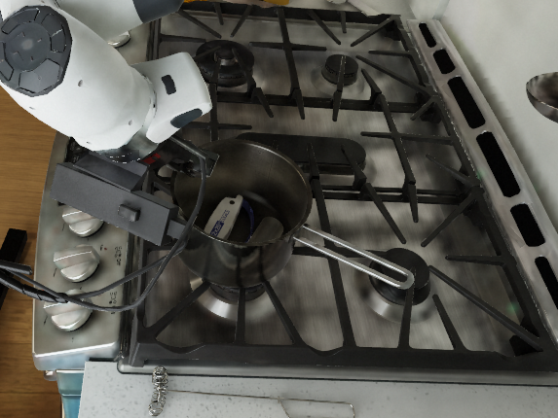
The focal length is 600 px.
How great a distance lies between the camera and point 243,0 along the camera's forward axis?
50.15 inches

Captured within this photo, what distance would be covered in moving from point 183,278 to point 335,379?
0.786 ft

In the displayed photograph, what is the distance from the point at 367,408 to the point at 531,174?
47.9 cm

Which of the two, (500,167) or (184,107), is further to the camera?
(500,167)

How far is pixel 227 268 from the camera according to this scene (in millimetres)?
708

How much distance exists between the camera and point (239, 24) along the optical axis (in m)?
1.15

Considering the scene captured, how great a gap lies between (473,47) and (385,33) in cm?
18.7

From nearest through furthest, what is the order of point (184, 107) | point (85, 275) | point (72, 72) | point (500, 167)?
point (72, 72), point (184, 107), point (85, 275), point (500, 167)

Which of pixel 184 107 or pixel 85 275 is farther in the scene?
pixel 85 275

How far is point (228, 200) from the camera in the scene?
0.82m

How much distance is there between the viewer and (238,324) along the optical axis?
72.3 cm

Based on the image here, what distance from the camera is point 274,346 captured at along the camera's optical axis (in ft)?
2.34

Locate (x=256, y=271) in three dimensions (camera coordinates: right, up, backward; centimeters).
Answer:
(-2.8, -7.3, -72.0)

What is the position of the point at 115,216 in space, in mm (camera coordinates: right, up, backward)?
(-161, -7, -576)

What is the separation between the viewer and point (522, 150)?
101.3cm

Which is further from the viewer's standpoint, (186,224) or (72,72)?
(186,224)

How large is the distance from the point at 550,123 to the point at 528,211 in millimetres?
145

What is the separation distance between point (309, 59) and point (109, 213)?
30.32 inches

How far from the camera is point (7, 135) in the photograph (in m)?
2.11

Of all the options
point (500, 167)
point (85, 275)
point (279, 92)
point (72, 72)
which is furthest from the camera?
point (279, 92)

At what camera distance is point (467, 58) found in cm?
118.1

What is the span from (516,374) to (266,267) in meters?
0.34

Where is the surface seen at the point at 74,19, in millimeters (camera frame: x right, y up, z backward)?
(-157, 145, -432)
